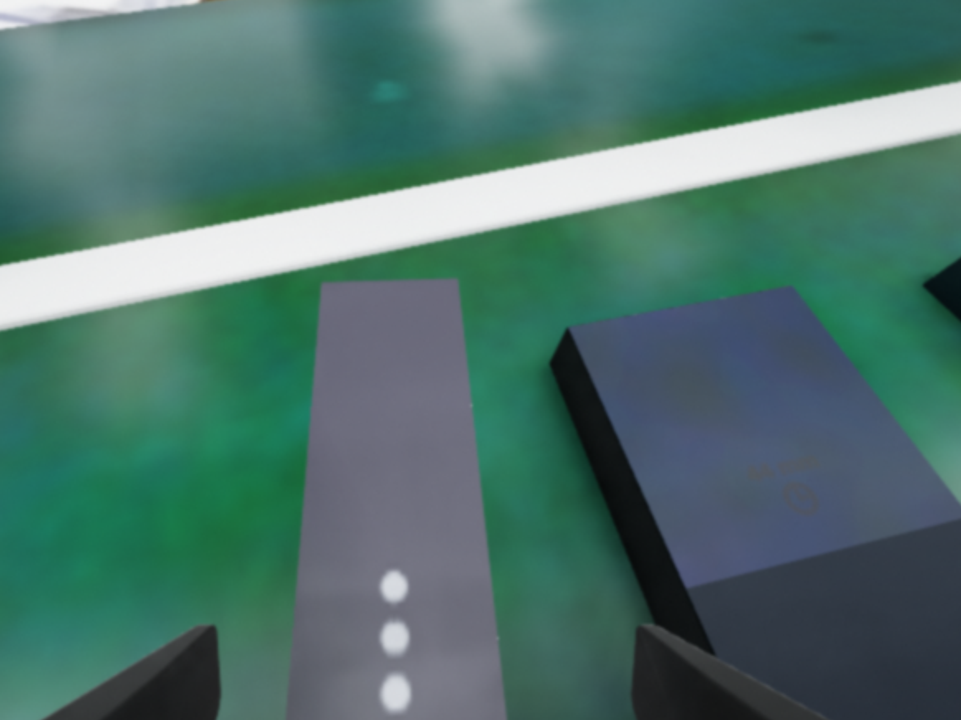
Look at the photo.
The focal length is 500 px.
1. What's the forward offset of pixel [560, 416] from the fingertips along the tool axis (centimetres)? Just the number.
15
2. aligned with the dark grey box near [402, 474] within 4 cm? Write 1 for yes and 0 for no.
1
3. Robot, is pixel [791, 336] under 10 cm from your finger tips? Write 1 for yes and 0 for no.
0
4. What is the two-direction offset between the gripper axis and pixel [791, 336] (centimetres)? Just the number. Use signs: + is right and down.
[16, -3]
